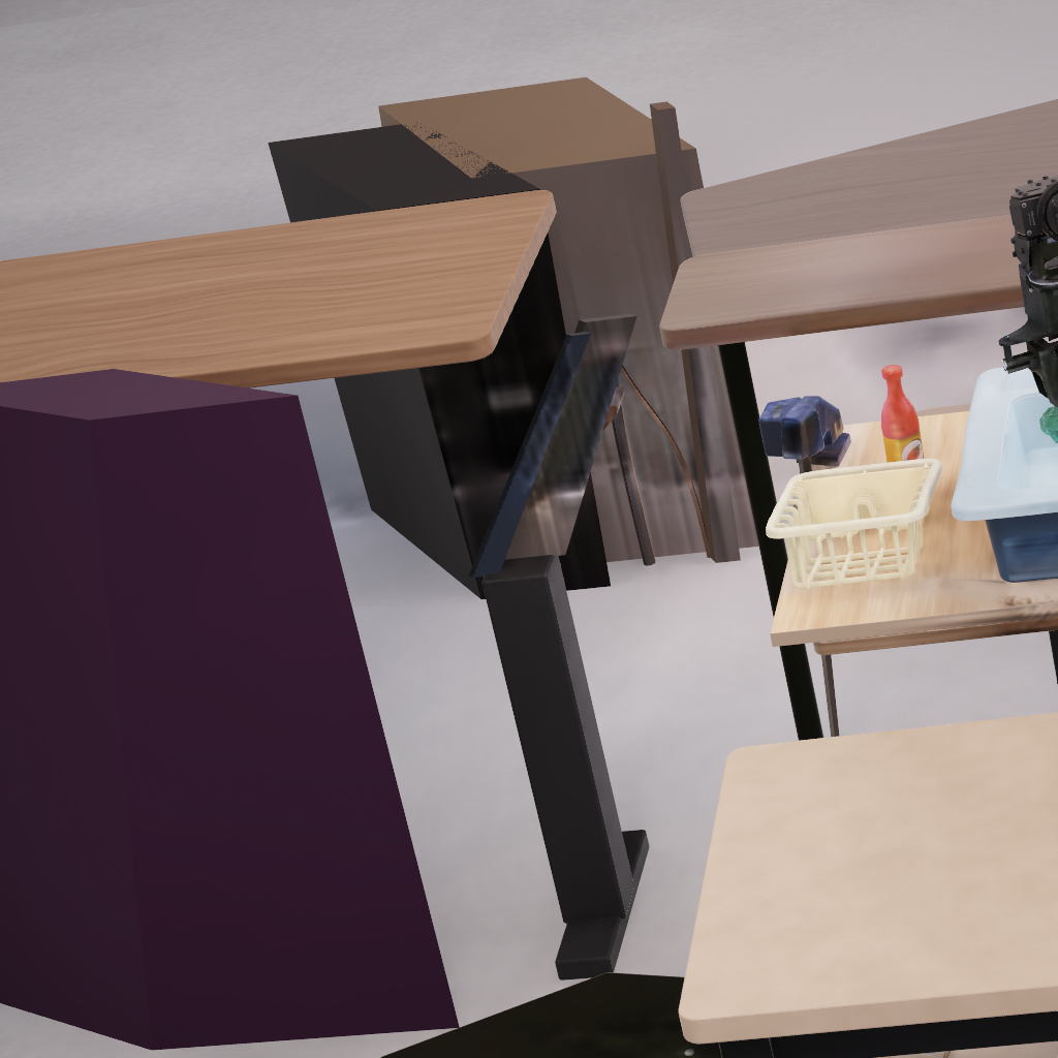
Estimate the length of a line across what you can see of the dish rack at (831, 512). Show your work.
Physical size ≈ 12.9 cm
Opposite edges: (766, 535), (924, 517)
Size in the image = sqrt((924 - 766)^2 + (535 - 517)^2) = 159 px
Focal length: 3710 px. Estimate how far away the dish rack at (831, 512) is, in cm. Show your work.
Distance from the camera = focal length * physical size / size in the image = 3710 * 12.9 / 159 = 301.0 cm
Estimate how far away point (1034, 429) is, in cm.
315.7
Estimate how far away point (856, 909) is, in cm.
268.3
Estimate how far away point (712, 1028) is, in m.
2.600
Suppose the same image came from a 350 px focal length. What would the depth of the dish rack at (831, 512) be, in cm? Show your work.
Distance from the camera = focal length * physical size / size in the image = 350 * 12.9 / 159 = 28.4 cm
